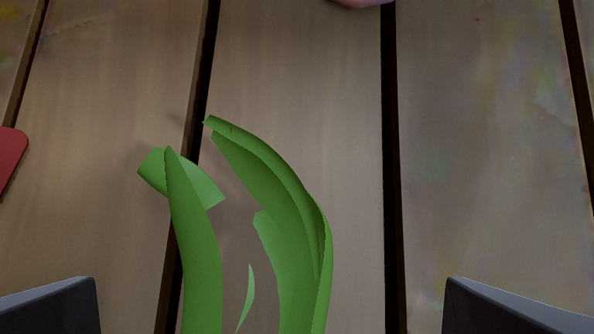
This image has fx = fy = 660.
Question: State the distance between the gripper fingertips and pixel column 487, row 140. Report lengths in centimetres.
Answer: 8.7

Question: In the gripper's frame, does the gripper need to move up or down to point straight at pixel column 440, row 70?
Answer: up

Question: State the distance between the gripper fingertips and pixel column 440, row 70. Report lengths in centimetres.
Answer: 9.8

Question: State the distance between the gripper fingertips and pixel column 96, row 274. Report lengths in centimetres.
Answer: 6.1

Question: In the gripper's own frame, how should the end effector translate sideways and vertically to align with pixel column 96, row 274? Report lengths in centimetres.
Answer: left by 4.4, down by 1.5

